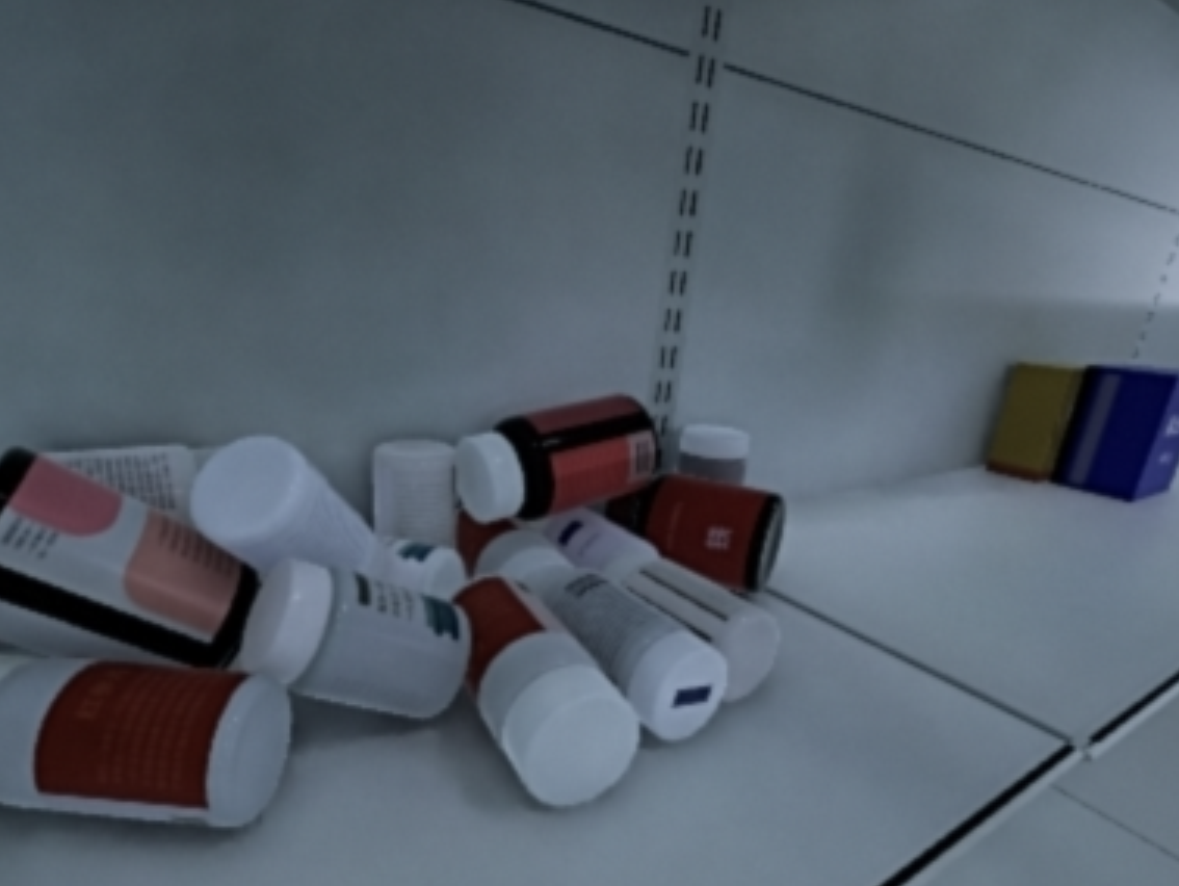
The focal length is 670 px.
What's the white bottle at <413, 672>'s width? (Unit: millimetres)
Answer:
Roughly 47 millimetres
What's the physical length of the white bottle at <413, 672>? (Unit: millimetres)
Answer:
Roughly 85 millimetres
Could you estimate how far the white bottle at <413, 672> is from the camera? (Unit: millimetres)
Answer:
Roughly 255 millimetres
